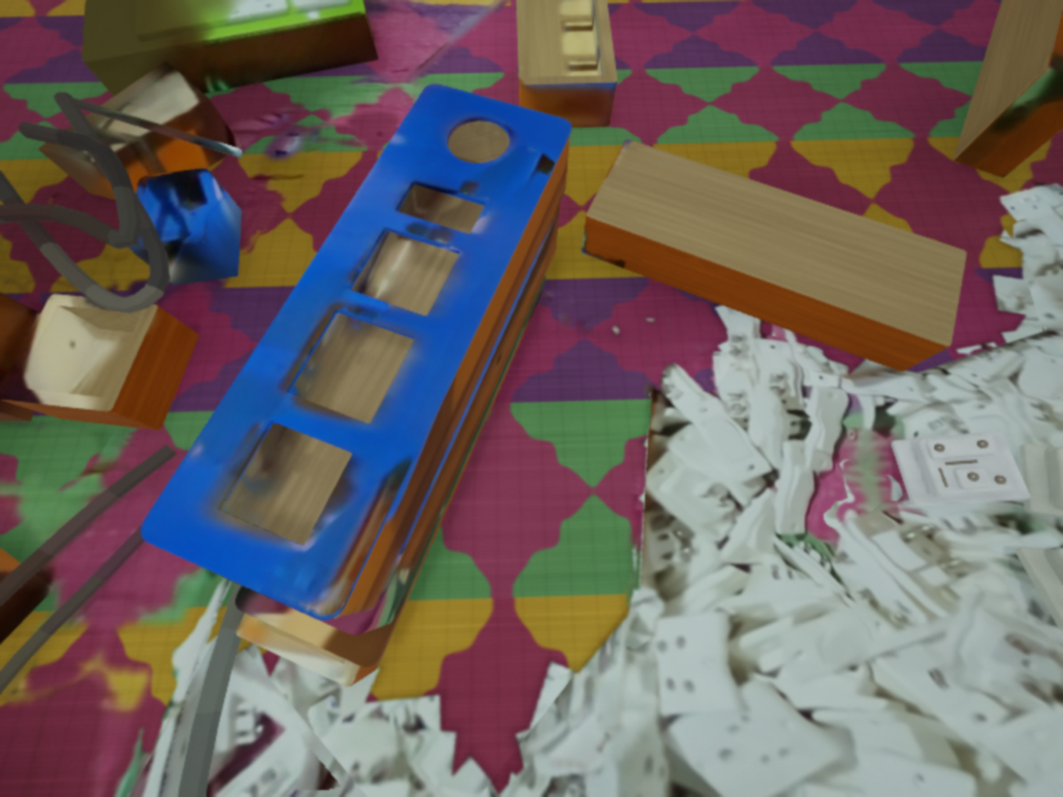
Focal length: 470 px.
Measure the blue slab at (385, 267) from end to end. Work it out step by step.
Physical size ≈ 23.8 cm
Opposite edges: (235, 582), (469, 92)
Apparent size = √((469 − 235)² + (582 − 92)²) = 543 px
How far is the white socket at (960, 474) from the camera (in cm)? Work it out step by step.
Physical size ≈ 3.9 cm
Opposite edges: (957, 434), (963, 503)
Apparent size = √((963 − 957)² + (503 − 434)²) = 69 px
Distance from the camera = focal length × physical size ÷ apparent size = 470 × 3.9 ÷ 69 = 26.6 cm
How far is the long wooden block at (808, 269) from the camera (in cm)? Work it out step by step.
Physical size ≈ 23.8 cm
Opposite edges: (593, 197), (954, 318)
Apparent size = √((954 − 593)² + (318 − 197)²) = 381 px
Distance from the camera = focal length × physical size ÷ apparent size = 470 × 23.8 ÷ 381 = 29.4 cm
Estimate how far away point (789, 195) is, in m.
0.322
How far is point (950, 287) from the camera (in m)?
0.297
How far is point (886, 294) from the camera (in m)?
0.295
